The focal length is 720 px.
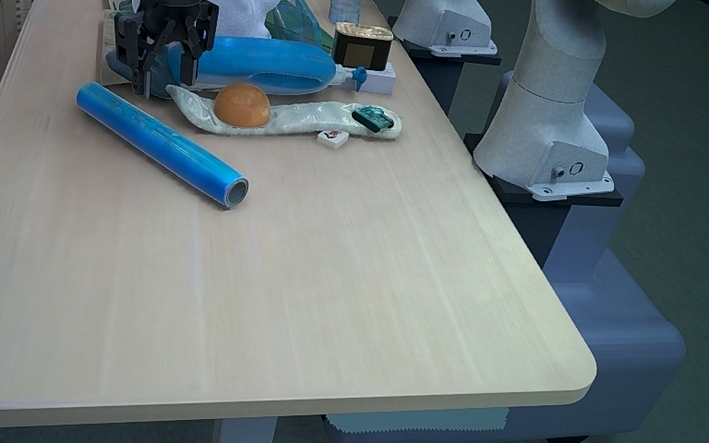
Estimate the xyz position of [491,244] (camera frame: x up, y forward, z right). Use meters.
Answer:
(-0.030, 0.947, 0.181)

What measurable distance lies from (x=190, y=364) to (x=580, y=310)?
0.99 metres

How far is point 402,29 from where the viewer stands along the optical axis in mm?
1459

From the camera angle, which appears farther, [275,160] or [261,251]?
[275,160]

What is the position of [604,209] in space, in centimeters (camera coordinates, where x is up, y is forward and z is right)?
(2.4, 139.2, 48.5)

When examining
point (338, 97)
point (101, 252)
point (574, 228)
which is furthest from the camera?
point (574, 228)

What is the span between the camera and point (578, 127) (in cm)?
103.7

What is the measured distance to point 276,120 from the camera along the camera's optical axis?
1.07 m

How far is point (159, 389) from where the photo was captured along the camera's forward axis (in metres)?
0.65

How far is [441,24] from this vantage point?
1.42m

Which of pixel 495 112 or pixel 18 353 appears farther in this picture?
pixel 495 112

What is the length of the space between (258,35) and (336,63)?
14.2cm

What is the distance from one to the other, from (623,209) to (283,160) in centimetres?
74.5

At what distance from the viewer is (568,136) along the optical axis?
103.2 centimetres

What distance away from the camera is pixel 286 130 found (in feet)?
3.47

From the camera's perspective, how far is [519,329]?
0.82 meters

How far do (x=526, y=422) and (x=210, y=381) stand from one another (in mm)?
943

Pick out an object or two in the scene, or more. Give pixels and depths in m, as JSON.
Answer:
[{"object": "blue cylindrical tube", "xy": [113, 116], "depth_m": 0.949}, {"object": "small green toy tank", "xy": [368, 113], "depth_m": 1.095}, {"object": "white tile", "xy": [338, 139], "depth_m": 1.065}, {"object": "long whitish pouch", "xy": [202, 106], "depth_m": 1.034}]
